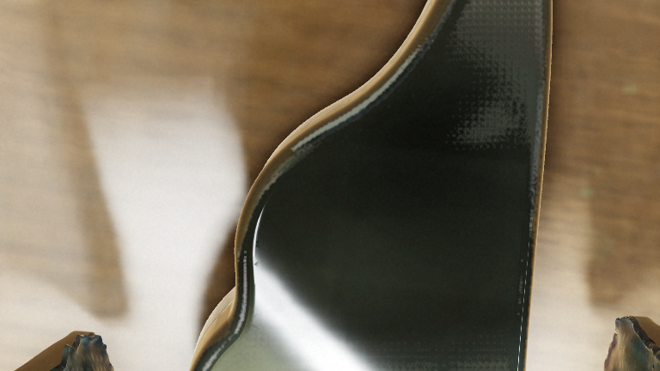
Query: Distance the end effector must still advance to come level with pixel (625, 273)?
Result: 0.011 m
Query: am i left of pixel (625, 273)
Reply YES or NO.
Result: YES
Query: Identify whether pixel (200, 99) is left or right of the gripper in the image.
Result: left
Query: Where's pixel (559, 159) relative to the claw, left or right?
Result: right
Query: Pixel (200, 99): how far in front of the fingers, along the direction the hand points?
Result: 0.016 m
